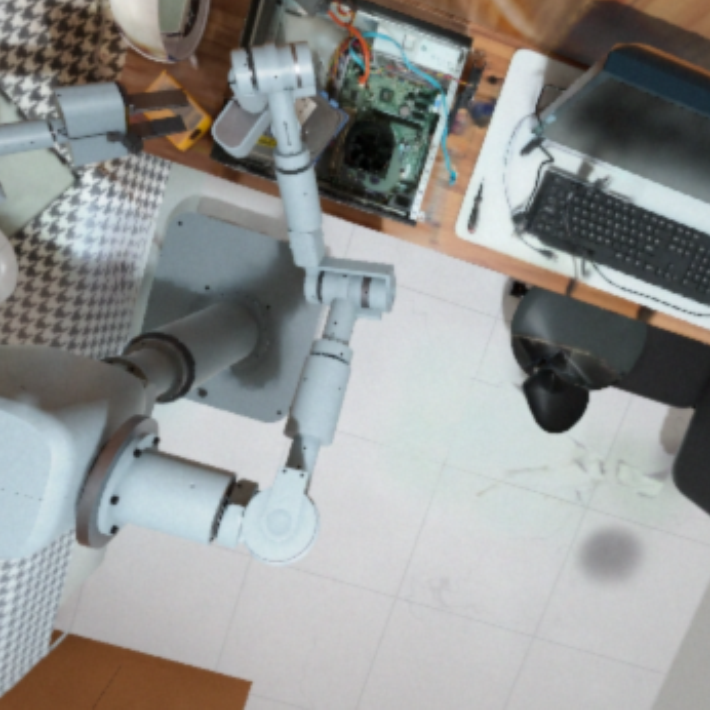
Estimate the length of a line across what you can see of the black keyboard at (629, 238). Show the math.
True size ≈ 14.1 cm
Edge pixels: (617, 270), (642, 207)
Apparent size = √((642 - 617)² + (270 - 207)²) = 68 px
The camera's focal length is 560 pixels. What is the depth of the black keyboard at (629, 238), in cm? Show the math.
Distance = focal length × true size / apparent size = 560 × 14.1 / 68 = 116.1 cm
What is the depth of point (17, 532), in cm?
60.9
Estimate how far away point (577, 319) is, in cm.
158.2
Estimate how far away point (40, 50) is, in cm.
123.7
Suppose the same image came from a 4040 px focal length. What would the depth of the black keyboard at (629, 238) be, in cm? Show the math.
Distance = focal length × true size / apparent size = 4040 × 14.1 / 68 = 837.7 cm
